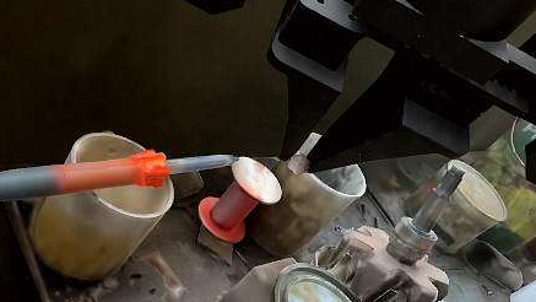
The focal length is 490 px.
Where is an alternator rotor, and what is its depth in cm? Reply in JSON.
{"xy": [394, 264], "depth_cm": 41.8}
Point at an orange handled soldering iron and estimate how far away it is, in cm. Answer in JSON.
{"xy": [137, 168], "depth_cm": 33.2}
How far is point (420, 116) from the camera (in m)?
0.180
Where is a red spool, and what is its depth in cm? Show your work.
Location: (268, 192)
Edges: (208, 231), (267, 169)
Span in the image = √((267 - 208)² + (231 - 169)²) = 86 px
Real span ≈ 8.2 cm
Depth = focal length · real span / span in the image = 490 · 8.2 / 86 = 46.7 cm
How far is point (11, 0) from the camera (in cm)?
39.6
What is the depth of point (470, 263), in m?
0.748
